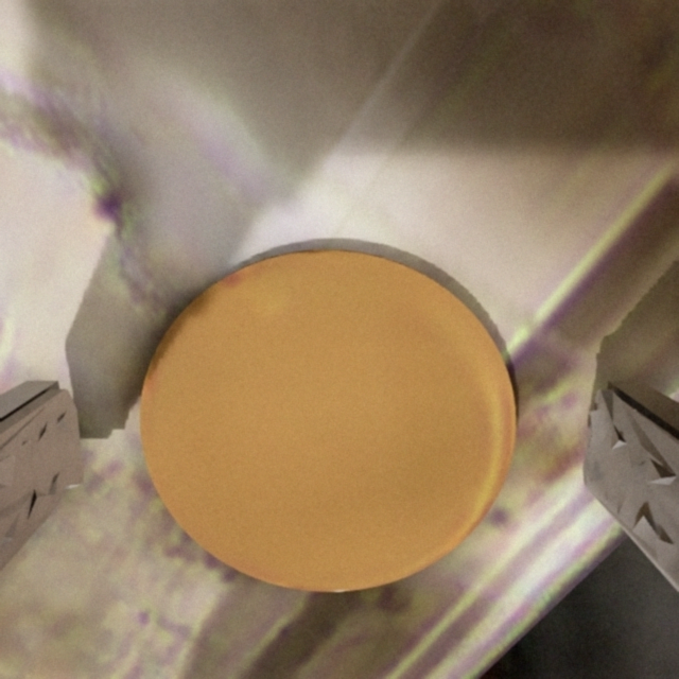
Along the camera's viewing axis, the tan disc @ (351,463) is 76 millimetres out.
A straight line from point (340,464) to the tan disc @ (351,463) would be 2 millimetres long.
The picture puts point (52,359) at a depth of 74 millimetres.
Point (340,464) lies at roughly 76 millimetres from the camera.
